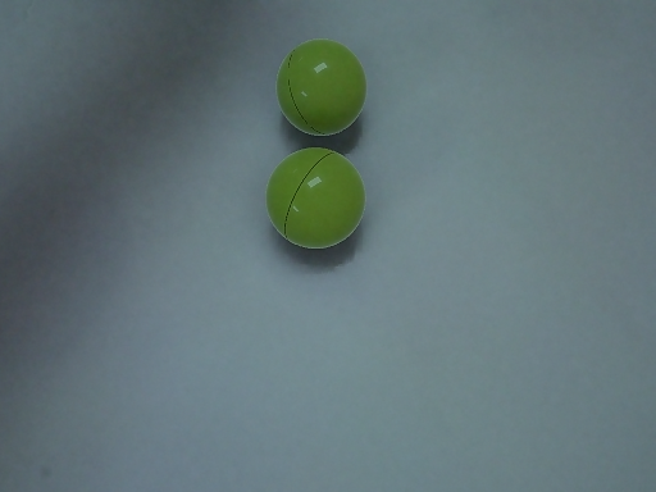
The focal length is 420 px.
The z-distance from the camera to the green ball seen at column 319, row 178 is 131 mm.
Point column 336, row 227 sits 135 mm from the camera.
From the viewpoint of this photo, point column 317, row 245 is 141 mm away.
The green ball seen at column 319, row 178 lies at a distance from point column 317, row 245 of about 23 mm.
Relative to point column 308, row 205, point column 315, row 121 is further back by 23 mm.
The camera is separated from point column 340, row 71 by 146 mm.
